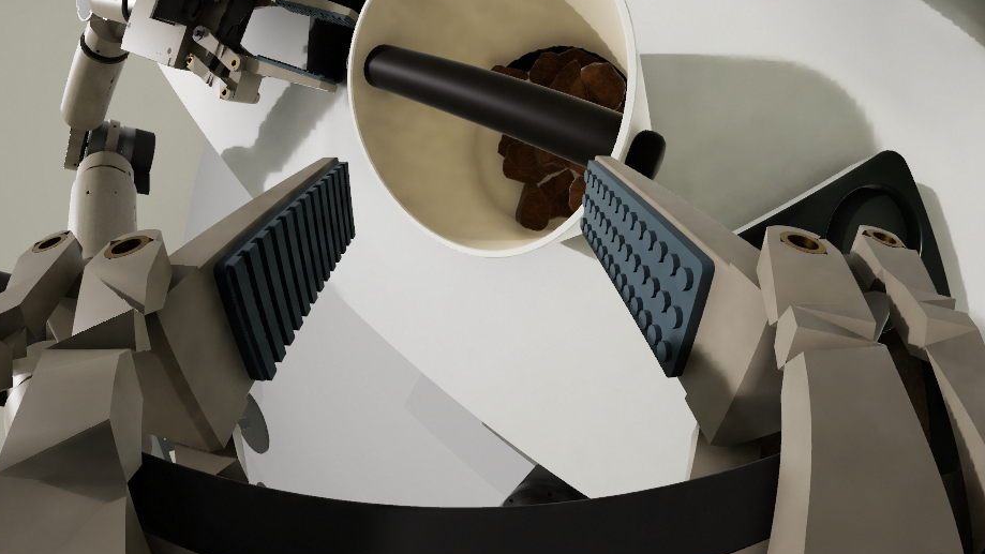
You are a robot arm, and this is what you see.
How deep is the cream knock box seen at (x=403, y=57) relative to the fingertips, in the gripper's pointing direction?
11.2 cm
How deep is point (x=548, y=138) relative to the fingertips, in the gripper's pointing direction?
5.8 cm
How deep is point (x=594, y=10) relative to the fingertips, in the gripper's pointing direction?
10.2 cm
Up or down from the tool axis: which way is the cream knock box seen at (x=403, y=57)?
Up
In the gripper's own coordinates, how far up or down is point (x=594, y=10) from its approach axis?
6.1 cm up
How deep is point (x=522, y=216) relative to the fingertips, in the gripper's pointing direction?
14.3 cm
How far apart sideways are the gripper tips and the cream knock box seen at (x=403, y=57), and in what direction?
3.2 cm left
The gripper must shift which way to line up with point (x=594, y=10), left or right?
Right
